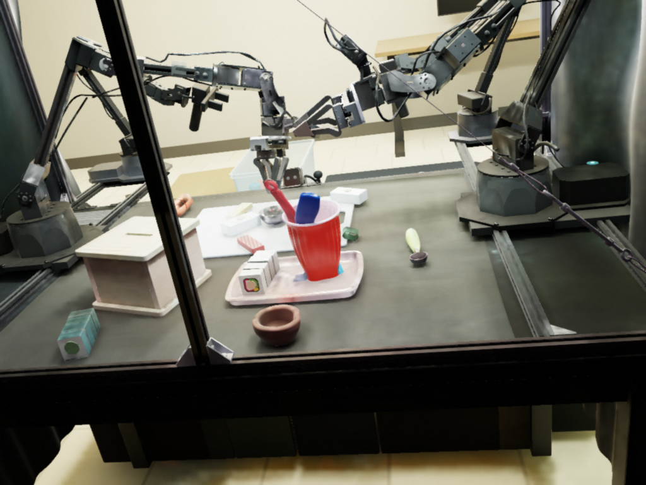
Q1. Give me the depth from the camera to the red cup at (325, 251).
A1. The depth is 94.7cm.

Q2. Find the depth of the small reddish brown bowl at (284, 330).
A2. Its depth is about 80.7cm.

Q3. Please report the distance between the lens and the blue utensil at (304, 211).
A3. 89.9cm.

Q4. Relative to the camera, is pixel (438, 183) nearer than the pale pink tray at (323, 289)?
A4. no

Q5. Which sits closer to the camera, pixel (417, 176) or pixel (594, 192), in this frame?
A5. It's pixel (594, 192).

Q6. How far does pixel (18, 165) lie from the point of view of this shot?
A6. About 139.7cm.

